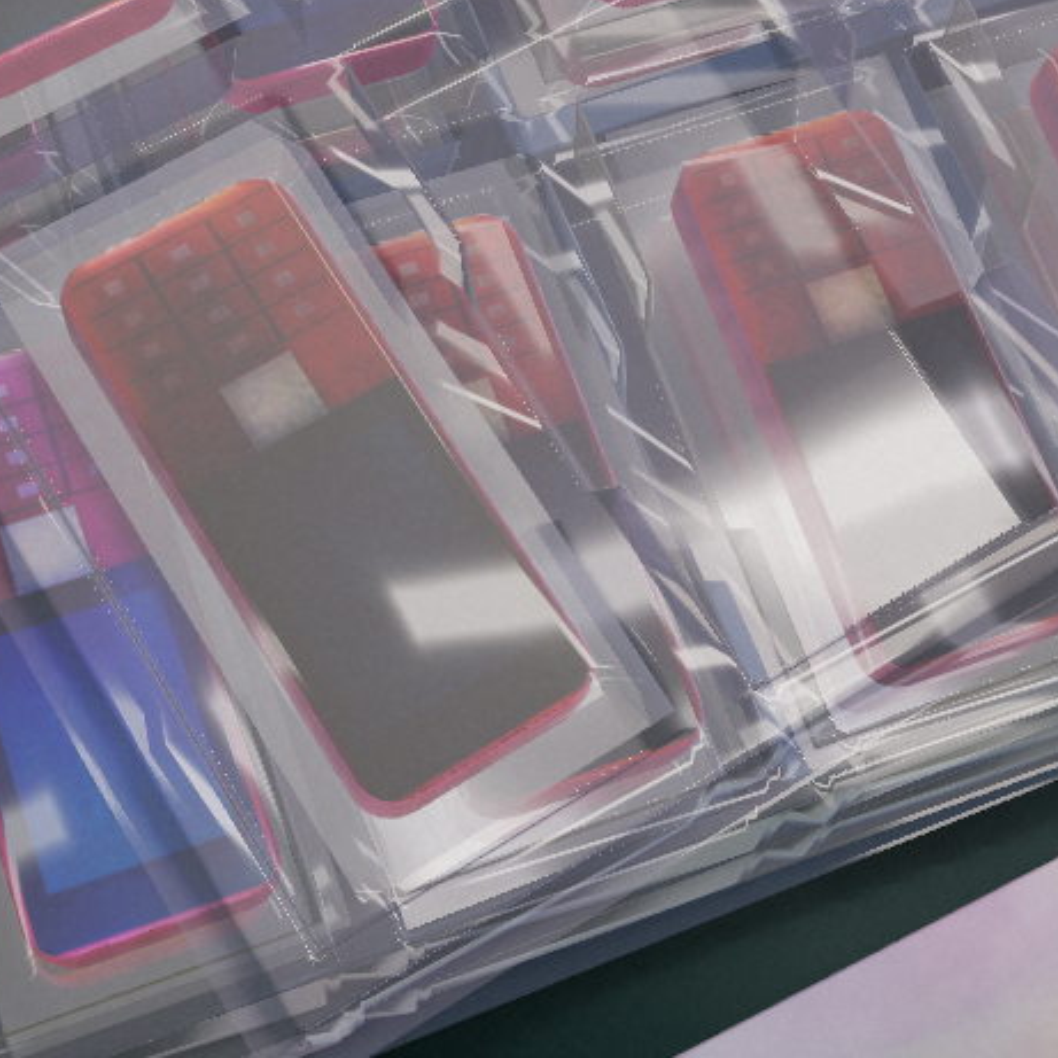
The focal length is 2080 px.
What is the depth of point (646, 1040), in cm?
40.7
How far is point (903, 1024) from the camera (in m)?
0.408
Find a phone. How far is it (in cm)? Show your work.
Pixel: (338, 471)
Endpoints: (146, 199), (515, 810)
Span in the image = √((515 − 146)² + (810 − 199)²) = 714 px
Actual span ≈ 12.7 cm
Distance from the camera = focal length × actual span / span in the image = 2080 × 12.7 / 714 = 37.0 cm
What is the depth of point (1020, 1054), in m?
0.408
